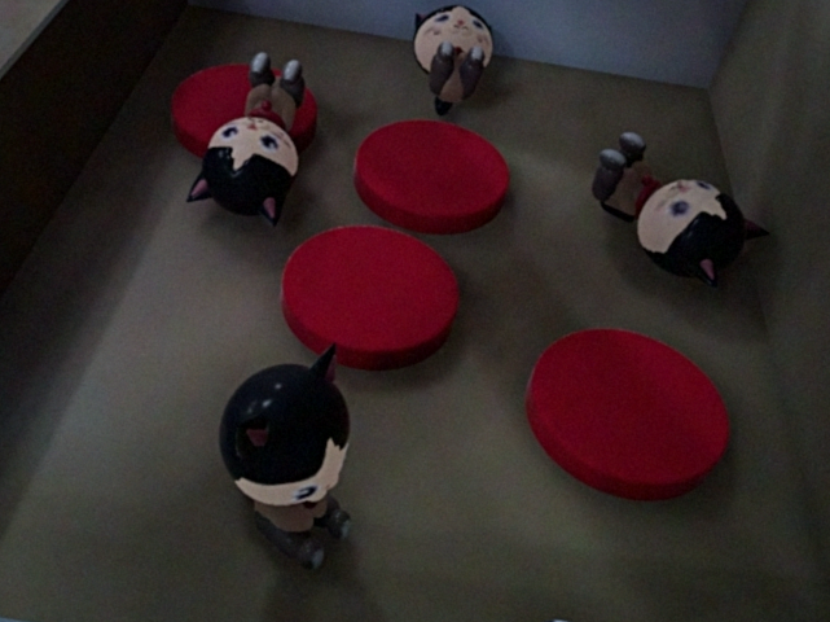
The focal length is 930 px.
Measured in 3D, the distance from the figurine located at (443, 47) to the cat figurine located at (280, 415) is 6.2 inches.
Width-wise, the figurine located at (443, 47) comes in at 0.9 inches.
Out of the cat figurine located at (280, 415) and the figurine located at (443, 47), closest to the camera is the cat figurine.
